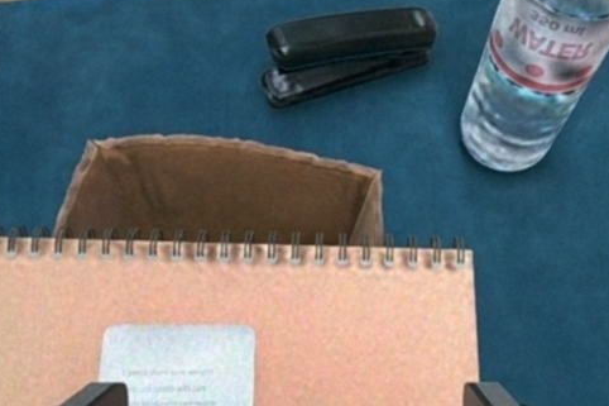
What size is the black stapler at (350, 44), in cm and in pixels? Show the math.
True span ≈ 12.2 cm
Opposite edges: (264, 71), (434, 19)
Span in the image = √((434 − 264)² + (71 − 19)²) = 178 px
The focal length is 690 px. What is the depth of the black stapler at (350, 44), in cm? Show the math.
Depth = focal length × true span ÷ span in the image = 690 × 12.2 ÷ 178 = 47.3 cm
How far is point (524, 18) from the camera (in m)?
0.333
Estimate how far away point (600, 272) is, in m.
0.435
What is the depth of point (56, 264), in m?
0.272
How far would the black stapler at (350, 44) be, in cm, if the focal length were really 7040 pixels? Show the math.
Depth = focal length × true span ÷ span in the image = 7040 × 12.2 ÷ 178 = 482.5 cm
